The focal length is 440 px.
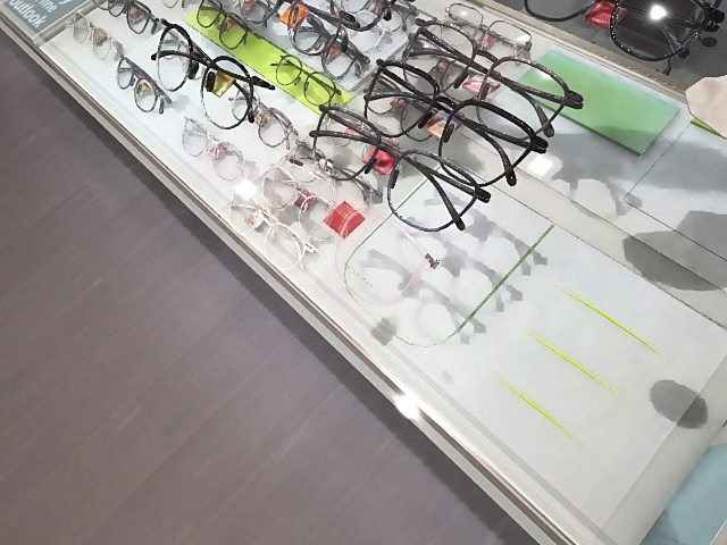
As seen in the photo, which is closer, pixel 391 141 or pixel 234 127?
pixel 391 141

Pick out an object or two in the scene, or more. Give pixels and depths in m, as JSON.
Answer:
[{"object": "clear pink eyeglass frames", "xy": [379, 261], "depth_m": 0.260}, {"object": "charcoal eyeglass frames", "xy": [444, 187], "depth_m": 0.277}, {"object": "mottled grey eyeglass frames", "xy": [536, 99], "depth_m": 0.296}, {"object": "black eyeglass frames", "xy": [470, 128], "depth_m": 0.292}]

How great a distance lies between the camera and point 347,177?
0.311 meters

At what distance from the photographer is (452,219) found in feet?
0.917

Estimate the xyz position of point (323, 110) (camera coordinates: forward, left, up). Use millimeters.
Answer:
(322, 29, 118)

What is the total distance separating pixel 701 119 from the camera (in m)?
0.296

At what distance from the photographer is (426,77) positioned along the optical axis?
1.010ft

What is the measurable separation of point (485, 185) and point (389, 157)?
71mm

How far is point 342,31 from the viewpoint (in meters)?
0.370

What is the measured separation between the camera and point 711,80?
0.298 metres

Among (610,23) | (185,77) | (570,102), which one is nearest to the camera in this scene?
(570,102)

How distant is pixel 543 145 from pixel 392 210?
10.1cm

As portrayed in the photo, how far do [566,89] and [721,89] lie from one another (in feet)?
0.340

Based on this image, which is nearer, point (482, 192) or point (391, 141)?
point (482, 192)

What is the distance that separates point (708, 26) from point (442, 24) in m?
0.185

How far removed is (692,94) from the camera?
0.996ft

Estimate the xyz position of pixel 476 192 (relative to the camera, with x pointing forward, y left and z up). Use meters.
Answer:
(0.270, -0.069, 0.049)

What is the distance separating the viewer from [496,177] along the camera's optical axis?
0.287m
